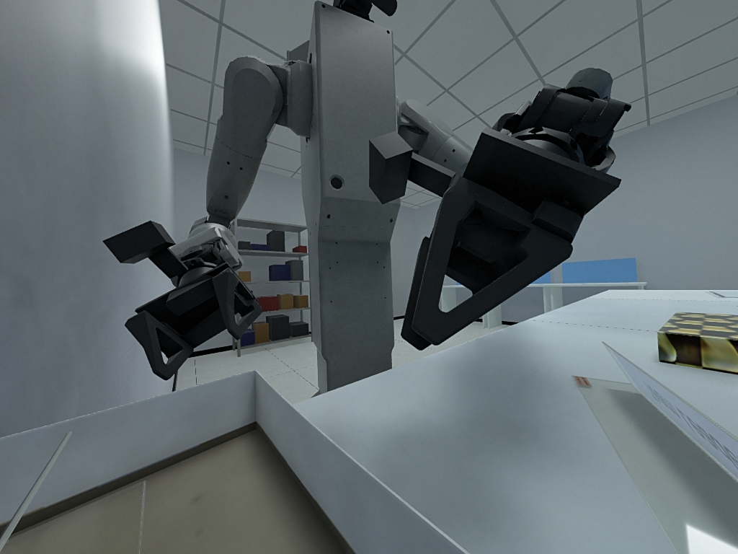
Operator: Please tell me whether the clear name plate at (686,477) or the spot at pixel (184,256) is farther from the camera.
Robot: The spot at pixel (184,256) is further.
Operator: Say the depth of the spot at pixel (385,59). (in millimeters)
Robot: The depth is 530 mm.
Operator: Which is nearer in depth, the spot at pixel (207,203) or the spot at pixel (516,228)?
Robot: The nearer one is the spot at pixel (516,228).
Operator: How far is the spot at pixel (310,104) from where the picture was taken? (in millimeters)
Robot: Around 542 mm.
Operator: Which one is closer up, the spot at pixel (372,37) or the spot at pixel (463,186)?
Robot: The closer one is the spot at pixel (463,186).
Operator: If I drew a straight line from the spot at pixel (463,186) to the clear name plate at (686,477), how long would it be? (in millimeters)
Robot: About 228 mm apart.
